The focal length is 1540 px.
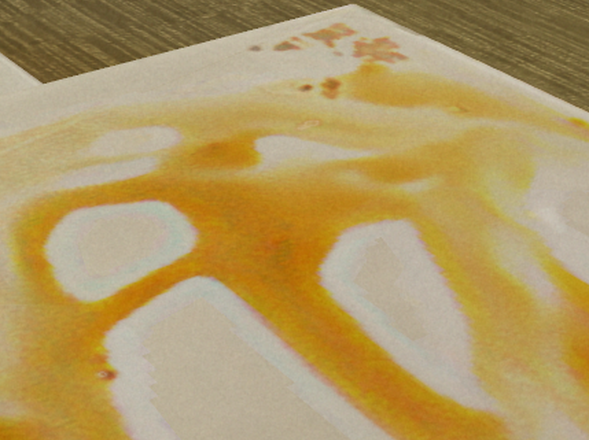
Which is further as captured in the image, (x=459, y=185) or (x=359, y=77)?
(x=359, y=77)

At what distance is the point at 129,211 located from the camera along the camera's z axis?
0.355 metres

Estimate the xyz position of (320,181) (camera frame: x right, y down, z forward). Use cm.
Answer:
(0.6, -0.9, 36.4)

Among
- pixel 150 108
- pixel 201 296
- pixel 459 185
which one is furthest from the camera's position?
pixel 150 108

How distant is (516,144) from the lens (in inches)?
14.87

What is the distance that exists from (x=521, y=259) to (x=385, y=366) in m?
0.050

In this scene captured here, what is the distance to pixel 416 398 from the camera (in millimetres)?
284

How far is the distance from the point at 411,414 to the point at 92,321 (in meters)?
0.071

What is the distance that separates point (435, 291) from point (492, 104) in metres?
0.097

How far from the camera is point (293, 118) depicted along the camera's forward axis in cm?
39.7

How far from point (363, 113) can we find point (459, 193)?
0.171ft

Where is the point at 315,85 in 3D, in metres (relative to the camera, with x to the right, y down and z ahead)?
(0.006, -0.036, 0.416)

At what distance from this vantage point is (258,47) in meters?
0.442

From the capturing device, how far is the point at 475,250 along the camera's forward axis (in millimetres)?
332

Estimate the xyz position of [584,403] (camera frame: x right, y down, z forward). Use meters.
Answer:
(0.053, 0.034, 0.279)

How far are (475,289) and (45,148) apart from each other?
125mm

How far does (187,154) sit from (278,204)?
0.036 metres

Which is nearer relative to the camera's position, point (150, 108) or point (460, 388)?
point (460, 388)

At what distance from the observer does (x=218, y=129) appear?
39.3 cm

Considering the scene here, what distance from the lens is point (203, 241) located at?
0.341 meters

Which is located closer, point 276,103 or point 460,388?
point 460,388

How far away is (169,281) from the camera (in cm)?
32.6

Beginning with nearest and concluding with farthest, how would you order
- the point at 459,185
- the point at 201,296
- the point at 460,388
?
the point at 460,388 < the point at 201,296 < the point at 459,185
